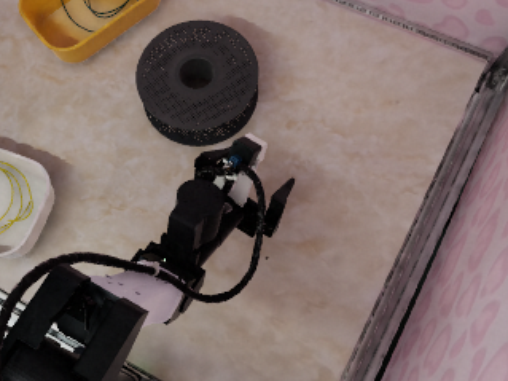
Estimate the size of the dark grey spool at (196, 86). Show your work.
Actual size ~ 20.7 cm
Endpoints: (196, 21), (196, 146)
Size in the image = 146 - 21 = 125 px
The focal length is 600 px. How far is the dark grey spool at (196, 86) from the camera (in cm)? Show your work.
Depth = focal length * actual size / size in the image = 600 * 20.7 / 125 = 99.4 cm
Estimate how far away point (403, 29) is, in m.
1.023
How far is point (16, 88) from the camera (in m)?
1.063
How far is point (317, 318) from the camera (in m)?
0.890
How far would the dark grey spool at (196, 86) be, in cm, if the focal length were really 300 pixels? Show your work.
Depth = focal length * actual size / size in the image = 300 * 20.7 / 125 = 49.7 cm
